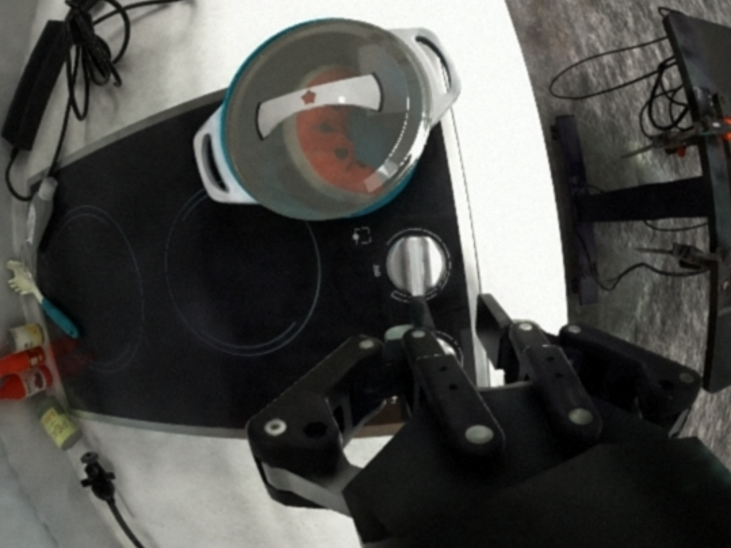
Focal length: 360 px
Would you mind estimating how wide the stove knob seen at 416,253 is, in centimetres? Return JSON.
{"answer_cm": 4.1}

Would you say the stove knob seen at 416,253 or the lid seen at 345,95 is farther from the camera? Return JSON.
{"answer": "stove knob"}

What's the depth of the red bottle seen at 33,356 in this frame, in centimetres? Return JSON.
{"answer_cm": 27.9}

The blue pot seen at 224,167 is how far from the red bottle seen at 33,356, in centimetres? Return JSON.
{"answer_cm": 40.2}

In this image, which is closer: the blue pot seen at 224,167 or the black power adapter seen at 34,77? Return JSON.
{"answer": "blue pot"}

